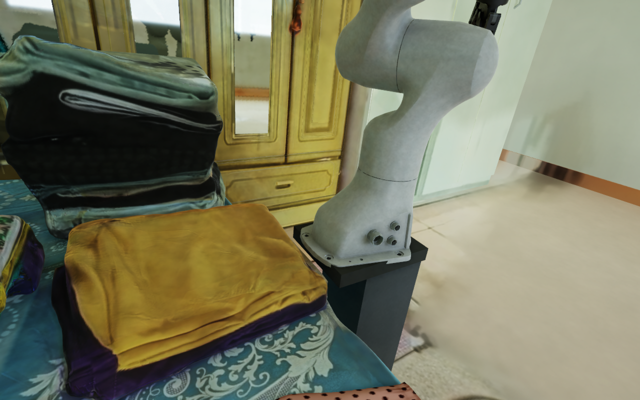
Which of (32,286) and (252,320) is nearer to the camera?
(252,320)

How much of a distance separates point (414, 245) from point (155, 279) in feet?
1.469

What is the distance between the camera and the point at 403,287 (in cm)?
68.0

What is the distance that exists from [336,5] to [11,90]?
3.484 ft

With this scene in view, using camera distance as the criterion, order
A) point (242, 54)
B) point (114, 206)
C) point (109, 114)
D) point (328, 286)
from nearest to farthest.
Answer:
point (109, 114) → point (114, 206) → point (328, 286) → point (242, 54)

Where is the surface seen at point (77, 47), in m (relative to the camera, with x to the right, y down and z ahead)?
(-0.389, -0.245, 0.536)

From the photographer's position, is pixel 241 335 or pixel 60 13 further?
pixel 60 13

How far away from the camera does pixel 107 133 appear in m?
0.572

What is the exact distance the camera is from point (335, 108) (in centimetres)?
143.5

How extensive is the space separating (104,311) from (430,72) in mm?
532

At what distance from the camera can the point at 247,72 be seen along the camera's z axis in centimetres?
116.7

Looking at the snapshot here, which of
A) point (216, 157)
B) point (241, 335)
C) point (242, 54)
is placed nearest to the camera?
point (241, 335)

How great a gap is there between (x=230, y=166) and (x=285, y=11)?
0.584m

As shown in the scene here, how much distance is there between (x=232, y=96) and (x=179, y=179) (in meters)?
0.617

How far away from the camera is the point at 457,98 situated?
1.618 feet

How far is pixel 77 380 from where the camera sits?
35.3 centimetres

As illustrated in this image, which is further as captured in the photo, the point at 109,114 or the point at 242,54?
the point at 242,54

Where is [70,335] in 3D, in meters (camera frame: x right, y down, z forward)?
(-0.299, 0.162, 0.400)

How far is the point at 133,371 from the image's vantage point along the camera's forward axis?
365 mm

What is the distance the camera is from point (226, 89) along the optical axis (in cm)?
115.8

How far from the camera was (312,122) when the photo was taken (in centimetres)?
140.0

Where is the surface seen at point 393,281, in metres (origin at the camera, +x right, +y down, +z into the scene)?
(0.143, 0.158, 0.651)

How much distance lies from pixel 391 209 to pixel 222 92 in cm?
83.3
